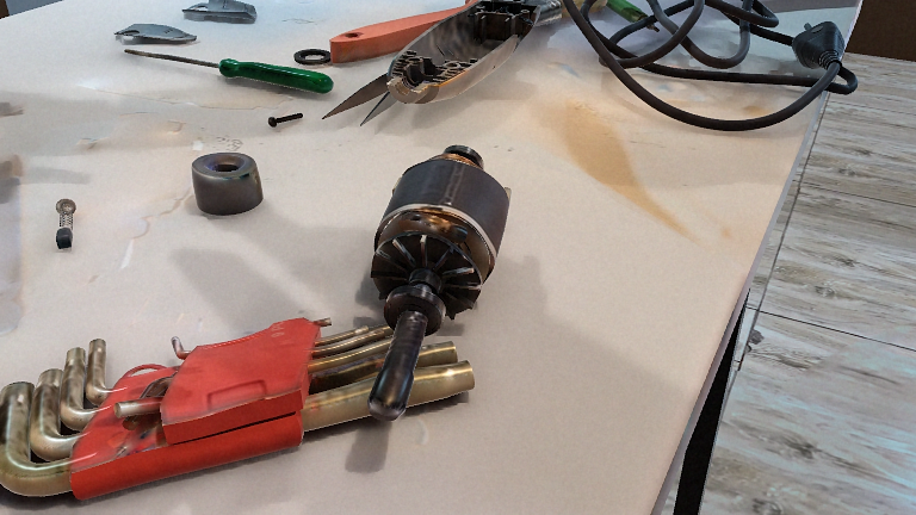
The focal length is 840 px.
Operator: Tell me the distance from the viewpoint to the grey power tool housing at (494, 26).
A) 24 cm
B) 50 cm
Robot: B) 50 cm
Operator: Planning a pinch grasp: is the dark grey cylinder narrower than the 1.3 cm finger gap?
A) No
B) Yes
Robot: A) No
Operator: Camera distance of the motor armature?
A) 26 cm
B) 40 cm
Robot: A) 26 cm
